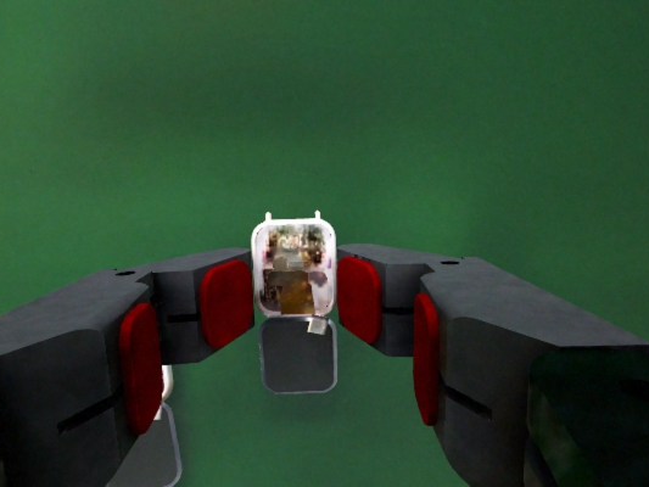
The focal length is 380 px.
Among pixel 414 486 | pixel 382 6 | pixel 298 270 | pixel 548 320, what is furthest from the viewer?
pixel 382 6

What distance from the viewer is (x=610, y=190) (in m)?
0.258

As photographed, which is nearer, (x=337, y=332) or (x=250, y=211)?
(x=337, y=332)

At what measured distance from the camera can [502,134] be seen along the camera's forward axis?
27.4cm

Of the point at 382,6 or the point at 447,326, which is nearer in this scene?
the point at 447,326

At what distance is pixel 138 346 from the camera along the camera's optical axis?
0.303 ft

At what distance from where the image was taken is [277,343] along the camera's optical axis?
0.174 meters

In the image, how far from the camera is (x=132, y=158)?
26.0 cm

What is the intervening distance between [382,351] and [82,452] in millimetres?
95

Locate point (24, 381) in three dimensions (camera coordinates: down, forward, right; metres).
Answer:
(0.025, 0.068, -0.054)

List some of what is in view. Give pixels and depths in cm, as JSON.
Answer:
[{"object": "watch", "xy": [289, 274], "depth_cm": 16.6}]

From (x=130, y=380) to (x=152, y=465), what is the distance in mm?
127

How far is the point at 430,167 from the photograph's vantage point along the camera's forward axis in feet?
0.860

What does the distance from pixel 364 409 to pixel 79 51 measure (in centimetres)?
33.3

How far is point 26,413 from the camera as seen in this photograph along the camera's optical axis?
6.8 centimetres

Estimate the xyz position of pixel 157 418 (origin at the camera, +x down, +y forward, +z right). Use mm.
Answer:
(87, 188, -83)

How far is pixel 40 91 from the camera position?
0.920 ft

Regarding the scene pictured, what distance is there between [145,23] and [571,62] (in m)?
0.338
